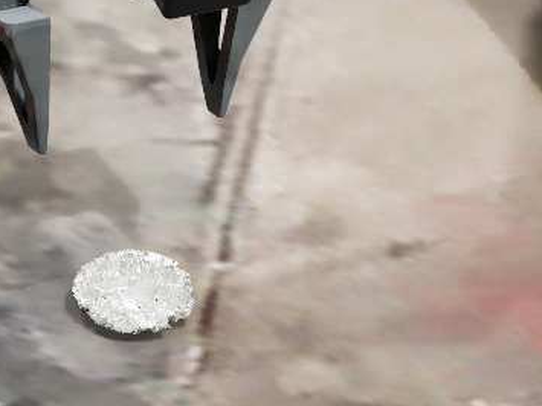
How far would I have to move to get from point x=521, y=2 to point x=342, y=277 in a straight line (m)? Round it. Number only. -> 0.3
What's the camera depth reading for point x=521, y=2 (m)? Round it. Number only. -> 2.1
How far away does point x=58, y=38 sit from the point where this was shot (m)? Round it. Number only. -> 2.0
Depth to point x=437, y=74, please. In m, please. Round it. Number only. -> 2.0
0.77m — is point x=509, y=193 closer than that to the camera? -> No
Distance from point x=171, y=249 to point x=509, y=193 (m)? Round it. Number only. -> 0.2
